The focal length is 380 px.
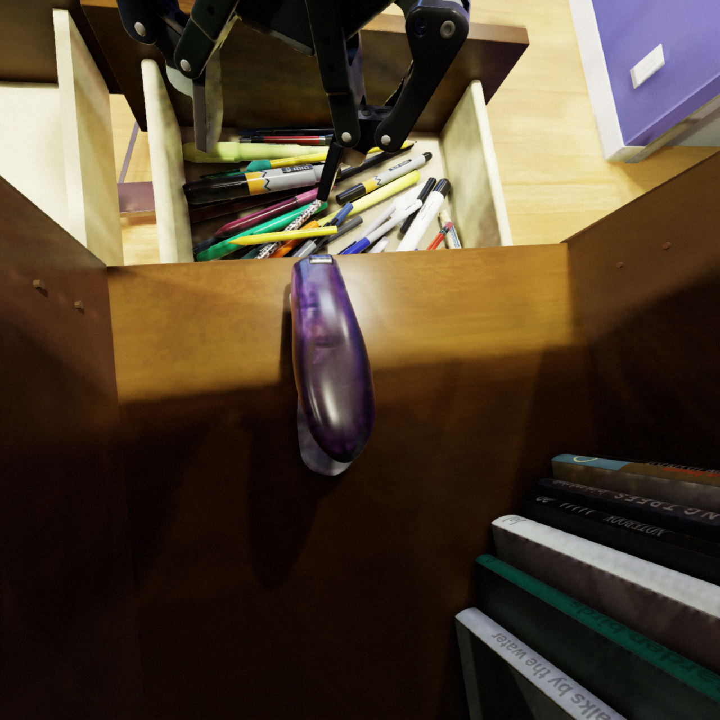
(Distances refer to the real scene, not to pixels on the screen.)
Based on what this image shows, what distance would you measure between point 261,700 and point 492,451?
20.4cm

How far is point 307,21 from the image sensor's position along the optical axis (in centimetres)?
14.9

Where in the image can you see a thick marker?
(241, 183)

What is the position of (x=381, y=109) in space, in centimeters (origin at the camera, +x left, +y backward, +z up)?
(-1.0, -18.2, 12.0)

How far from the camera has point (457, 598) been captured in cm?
24.8

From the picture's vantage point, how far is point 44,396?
5.84 inches

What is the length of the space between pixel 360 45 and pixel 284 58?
0.185 m

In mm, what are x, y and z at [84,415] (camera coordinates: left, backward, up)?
(129, -178, -26)

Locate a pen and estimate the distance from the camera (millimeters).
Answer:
(379,230), 375 millimeters

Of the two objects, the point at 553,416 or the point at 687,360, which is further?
the point at 553,416

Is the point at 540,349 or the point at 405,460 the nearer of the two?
the point at 405,460

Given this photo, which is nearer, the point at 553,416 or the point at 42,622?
the point at 42,622

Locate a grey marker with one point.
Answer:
(386,177)

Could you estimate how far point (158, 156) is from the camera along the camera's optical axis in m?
0.286

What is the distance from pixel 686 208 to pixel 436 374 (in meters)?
0.172

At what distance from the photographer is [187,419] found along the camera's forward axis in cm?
22.5

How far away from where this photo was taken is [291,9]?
147 mm

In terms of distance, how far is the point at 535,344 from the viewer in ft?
0.932

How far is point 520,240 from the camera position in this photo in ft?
5.226

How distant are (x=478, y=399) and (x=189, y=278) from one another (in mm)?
209
